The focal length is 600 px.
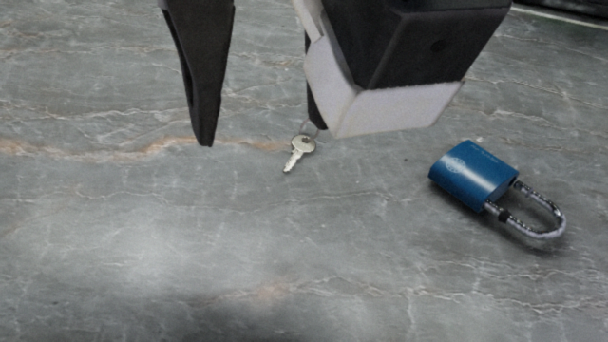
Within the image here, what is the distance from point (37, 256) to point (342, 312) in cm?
13.9

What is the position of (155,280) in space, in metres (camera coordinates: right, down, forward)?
(-0.066, 0.049, 0.266)

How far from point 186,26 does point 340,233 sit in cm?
14.4

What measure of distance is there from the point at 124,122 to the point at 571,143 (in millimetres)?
275

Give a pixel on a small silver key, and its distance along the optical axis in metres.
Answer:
(297,143), 0.341 metres

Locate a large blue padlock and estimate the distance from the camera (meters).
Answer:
(484, 170), 0.324 meters

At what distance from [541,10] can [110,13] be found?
1.178 feet

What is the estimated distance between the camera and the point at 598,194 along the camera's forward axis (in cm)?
34.5

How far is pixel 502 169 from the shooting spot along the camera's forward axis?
32.6 cm

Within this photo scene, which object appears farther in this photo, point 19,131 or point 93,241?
point 19,131

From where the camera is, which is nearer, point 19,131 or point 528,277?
point 528,277

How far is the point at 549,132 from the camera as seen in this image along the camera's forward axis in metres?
0.38

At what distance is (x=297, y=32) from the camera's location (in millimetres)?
439

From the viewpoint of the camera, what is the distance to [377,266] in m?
0.29

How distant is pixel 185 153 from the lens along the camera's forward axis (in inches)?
12.96

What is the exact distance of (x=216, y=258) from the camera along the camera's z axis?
279 mm

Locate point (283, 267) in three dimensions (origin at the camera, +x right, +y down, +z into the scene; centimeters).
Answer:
(-1.0, 4.5, 27.9)

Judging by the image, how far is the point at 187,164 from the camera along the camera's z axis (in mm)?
323

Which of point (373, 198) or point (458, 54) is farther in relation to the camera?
point (373, 198)
